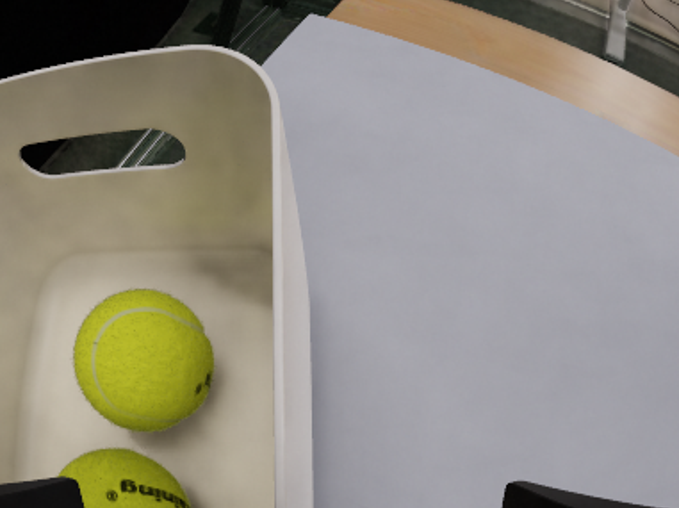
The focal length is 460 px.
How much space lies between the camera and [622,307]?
23.5 cm

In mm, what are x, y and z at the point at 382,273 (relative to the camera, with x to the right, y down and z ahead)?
(24, 11, 251)

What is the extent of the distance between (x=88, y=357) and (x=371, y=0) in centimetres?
38.0

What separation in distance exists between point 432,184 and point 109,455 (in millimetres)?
228

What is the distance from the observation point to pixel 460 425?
216mm

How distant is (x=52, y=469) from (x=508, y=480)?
0.244 meters

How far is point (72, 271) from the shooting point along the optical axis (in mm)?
247

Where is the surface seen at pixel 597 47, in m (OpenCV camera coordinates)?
(0.840, -0.644, 1.193)

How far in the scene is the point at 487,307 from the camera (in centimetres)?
24.0

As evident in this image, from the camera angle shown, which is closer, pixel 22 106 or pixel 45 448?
pixel 22 106

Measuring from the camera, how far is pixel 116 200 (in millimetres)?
200

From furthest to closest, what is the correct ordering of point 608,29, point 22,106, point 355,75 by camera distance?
point 608,29 > point 355,75 > point 22,106

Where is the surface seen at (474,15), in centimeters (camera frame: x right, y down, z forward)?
(12.8, -22.0, 37.0)

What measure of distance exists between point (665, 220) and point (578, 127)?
0.092 m

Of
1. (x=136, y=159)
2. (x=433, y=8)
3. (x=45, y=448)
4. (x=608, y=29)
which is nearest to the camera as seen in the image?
(x=45, y=448)

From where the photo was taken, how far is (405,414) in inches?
8.66

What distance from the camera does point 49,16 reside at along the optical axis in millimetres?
803

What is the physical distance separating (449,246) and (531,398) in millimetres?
97

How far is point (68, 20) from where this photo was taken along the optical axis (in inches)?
34.26

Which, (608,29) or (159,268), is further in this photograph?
(608,29)

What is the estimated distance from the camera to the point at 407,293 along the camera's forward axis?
0.246m

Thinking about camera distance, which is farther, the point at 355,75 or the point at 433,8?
the point at 433,8

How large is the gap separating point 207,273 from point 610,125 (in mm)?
298
